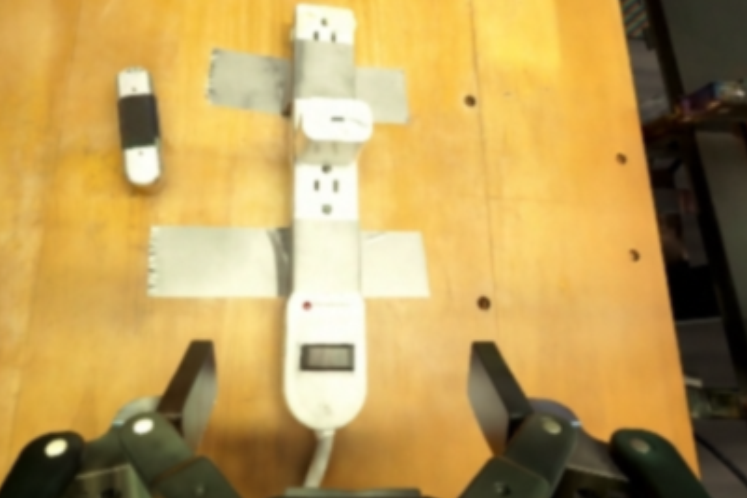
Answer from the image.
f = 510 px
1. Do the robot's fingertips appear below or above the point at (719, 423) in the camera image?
above
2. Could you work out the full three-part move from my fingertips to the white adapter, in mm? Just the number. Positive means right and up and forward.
-3, 53, 138
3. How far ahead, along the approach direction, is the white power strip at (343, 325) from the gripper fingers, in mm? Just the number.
115
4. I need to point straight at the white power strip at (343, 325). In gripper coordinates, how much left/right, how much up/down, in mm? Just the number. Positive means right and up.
4, -58
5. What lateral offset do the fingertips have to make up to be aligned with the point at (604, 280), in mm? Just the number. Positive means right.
202
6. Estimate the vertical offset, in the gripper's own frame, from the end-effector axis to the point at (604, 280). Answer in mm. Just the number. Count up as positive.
-62
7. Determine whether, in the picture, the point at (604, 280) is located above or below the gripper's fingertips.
above
